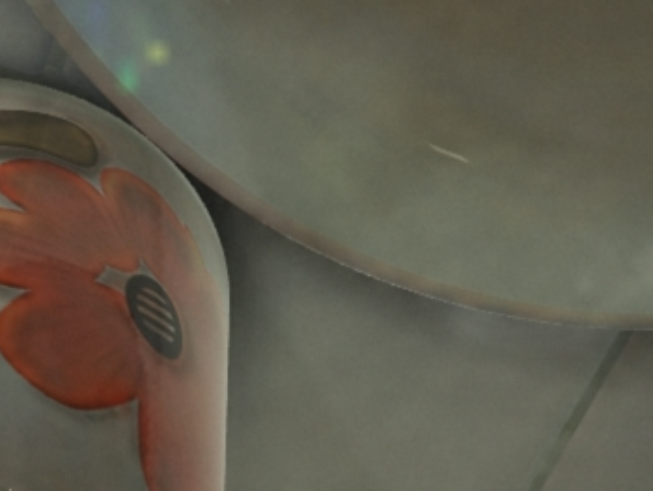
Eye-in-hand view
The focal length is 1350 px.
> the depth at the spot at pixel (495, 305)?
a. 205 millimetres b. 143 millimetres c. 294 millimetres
a
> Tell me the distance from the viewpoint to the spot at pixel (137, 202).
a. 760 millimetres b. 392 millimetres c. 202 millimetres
c
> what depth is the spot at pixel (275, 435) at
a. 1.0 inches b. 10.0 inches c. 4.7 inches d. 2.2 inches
b
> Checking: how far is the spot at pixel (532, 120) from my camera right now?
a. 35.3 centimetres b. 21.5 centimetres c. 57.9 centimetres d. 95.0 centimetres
b
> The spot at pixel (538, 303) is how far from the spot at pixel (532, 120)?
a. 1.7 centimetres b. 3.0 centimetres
b
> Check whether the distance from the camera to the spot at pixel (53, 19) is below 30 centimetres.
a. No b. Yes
b
